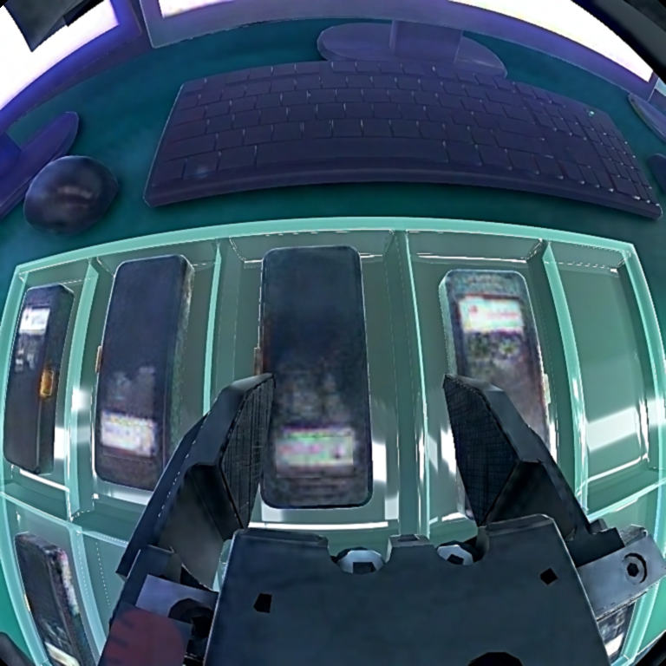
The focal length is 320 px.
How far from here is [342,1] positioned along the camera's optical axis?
0.418 feet

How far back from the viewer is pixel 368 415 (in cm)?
12.3

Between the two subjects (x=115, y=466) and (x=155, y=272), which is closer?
(x=115, y=466)

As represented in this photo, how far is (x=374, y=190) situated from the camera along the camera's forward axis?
176 mm

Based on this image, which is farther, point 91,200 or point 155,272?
point 91,200

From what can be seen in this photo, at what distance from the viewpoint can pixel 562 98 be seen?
196mm

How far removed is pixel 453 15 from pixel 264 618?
0.915 ft

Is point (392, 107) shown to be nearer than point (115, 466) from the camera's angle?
No

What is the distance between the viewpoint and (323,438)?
0.393 ft

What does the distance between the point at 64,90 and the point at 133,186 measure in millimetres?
386

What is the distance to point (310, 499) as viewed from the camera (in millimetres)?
113

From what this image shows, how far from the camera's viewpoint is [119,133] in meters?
0.21

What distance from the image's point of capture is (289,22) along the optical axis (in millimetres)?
267

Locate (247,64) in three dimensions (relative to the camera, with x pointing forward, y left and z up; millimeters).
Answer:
(230, 84, 264)

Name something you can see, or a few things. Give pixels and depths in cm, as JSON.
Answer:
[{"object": "black mouse", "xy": [76, 180], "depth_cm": 15.3}, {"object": "black keyboard", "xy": [550, 136], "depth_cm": 18.1}]

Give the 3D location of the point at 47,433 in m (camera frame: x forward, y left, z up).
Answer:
(0.124, 0.161, -0.057)

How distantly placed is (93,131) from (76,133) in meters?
0.03

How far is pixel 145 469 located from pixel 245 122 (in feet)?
0.69
